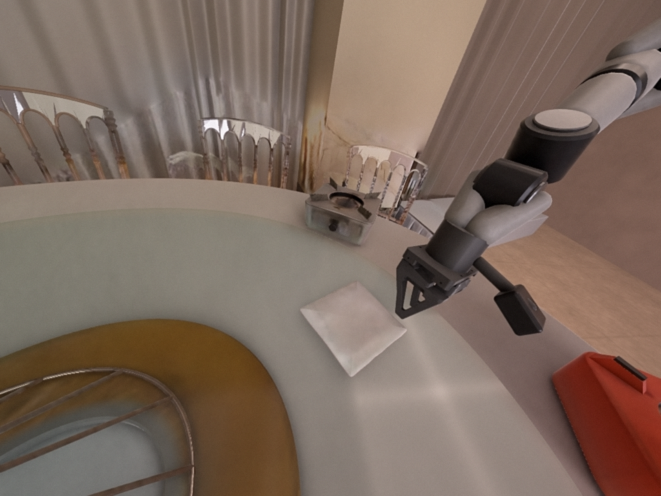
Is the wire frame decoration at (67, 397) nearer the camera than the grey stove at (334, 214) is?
Yes
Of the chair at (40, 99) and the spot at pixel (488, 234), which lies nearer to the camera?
The spot at pixel (488, 234)
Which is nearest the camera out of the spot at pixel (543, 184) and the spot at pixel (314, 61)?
The spot at pixel (543, 184)
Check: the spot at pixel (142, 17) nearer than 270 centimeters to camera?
Yes
